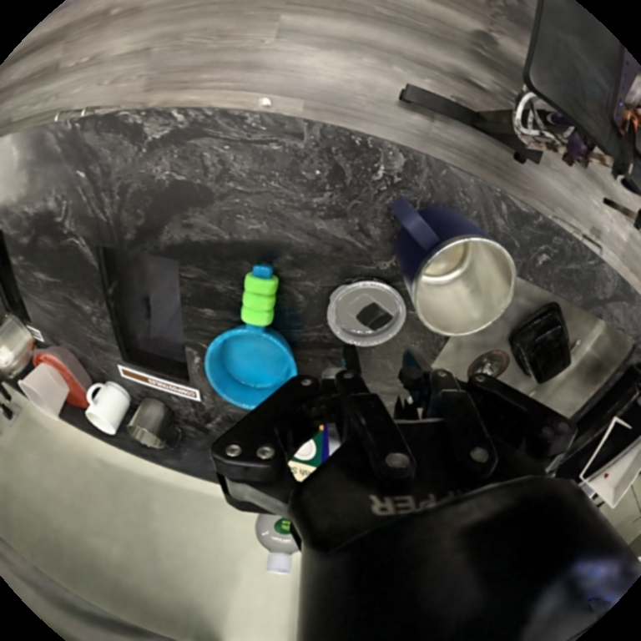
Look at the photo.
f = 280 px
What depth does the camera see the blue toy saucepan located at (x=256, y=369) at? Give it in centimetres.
37.8 centimetres
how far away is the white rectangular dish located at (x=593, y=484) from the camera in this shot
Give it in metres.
0.371 metres
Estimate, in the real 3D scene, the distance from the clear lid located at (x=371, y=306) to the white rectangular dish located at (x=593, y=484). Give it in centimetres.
74.1 centimetres
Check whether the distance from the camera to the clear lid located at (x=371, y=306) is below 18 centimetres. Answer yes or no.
no
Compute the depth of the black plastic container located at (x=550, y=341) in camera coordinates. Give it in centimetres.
46.3 centimetres
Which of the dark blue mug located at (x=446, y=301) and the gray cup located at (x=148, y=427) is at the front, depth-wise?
the dark blue mug
